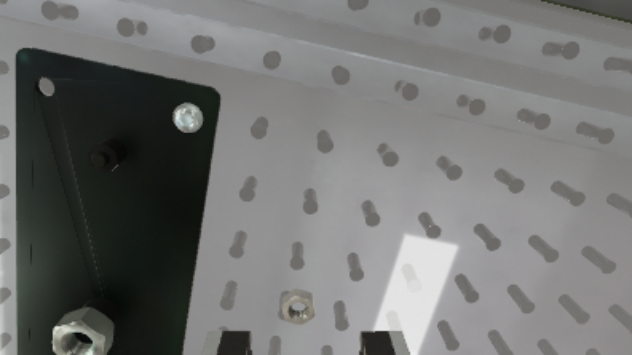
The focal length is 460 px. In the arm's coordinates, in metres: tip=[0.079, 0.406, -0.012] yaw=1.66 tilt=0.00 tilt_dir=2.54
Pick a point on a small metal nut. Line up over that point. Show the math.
Small metal nut: pixel (294, 298)
Where the gripper would land: (305, 301)
Gap right in the image: about -0.004 m
Gap up in the image: about 0.006 m
Image right, in the arm's axes = (cos(yaw), sin(yaw)) = (cos(1.66), sin(1.66)) = (-0.089, 0.996)
Image up, in the arm's axes = (-sin(yaw), cos(yaw)) = (-0.996, -0.089)
Move = gap right * image right + gap up * image up = -0.004 * (-0.089, 0.996) + 0.006 * (-0.996, -0.089) = (-0.006, -0.005) m
Target = tip + move = (0.079, 0.406) + (-0.006, -0.005) = (0.073, 0.401) m
Distance to move = sqrt((-0.006)^2 + (-0.005)^2) = 0.008 m
Lined up before moving (within 0.02 m)? 0.008 < 0.02, so yes
